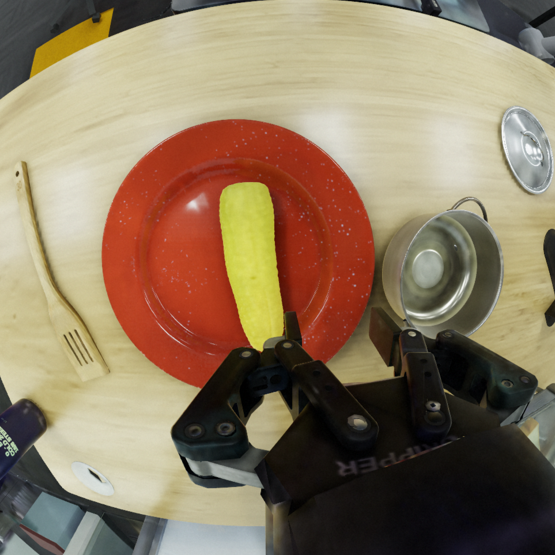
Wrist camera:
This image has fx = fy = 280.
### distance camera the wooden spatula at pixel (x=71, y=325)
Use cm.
approximately 26.4cm

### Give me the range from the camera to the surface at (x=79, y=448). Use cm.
approximately 31.1cm

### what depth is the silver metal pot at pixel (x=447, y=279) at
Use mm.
approximately 259mm

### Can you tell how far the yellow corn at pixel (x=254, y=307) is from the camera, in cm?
approximately 22.3cm

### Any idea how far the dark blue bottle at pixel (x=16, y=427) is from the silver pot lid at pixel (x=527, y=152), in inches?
approximately 31.8in

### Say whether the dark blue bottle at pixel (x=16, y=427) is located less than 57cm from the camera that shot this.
yes

